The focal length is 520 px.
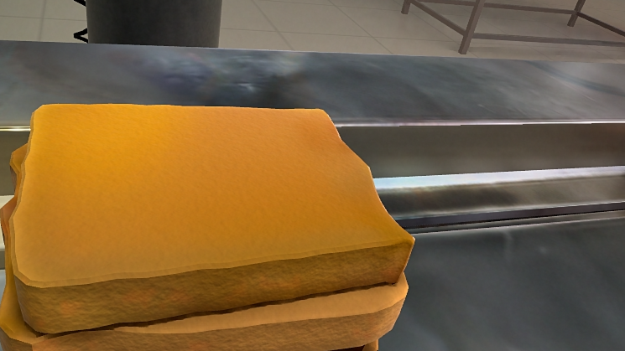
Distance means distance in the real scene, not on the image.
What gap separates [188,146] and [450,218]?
0.22 meters

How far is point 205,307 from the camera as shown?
0.331 ft

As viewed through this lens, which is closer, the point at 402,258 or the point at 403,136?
the point at 402,258

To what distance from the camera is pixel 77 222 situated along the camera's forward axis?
0.10 metres

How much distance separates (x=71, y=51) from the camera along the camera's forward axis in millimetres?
325

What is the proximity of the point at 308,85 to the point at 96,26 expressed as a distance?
1.188 ft

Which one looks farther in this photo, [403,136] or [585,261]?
[403,136]

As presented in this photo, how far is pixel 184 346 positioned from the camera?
10.1cm

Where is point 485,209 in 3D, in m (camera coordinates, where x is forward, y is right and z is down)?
(0.327, 0.106, 0.021)

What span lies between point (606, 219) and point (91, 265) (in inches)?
10.21

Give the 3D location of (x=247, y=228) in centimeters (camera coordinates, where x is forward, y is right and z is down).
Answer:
(10.6, -1.3, 1.1)

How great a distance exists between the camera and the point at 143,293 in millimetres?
92

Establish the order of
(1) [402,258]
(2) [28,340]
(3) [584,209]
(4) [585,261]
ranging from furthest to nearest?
(3) [584,209] > (4) [585,261] > (1) [402,258] > (2) [28,340]

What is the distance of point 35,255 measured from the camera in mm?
89

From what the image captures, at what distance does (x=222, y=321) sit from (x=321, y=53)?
32.3 cm

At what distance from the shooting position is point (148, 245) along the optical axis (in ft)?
0.32

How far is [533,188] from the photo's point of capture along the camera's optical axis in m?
0.36

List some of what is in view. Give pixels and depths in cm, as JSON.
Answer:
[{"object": "toast slice", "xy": [92, 174], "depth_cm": 11.2}]
